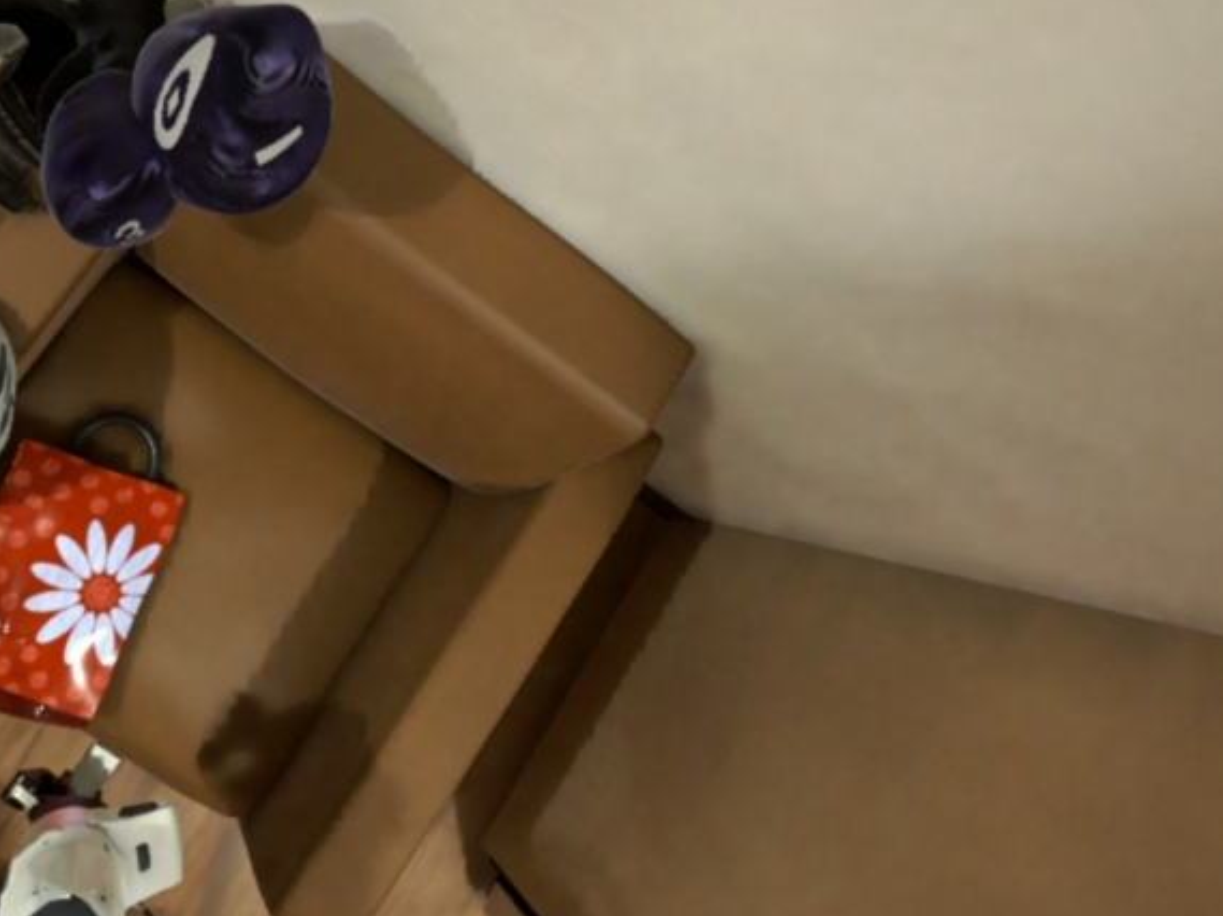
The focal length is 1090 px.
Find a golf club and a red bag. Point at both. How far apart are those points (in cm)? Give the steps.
Golf club: pixel (104, 158), depth ≈ 79.3 cm
Red bag: pixel (78, 570), depth ≈ 127.9 cm
Gap in the image plane ≈ 44.6 cm
Depth gap = 127.9 - 79.3 = 48.6 cm
Distance = √(gap in the image plane² + depth gap²) = √(44.6² + 48.6²) = 66.0 cm
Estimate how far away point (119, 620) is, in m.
1.29
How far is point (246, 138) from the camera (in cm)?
79.2
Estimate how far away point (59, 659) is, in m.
1.26
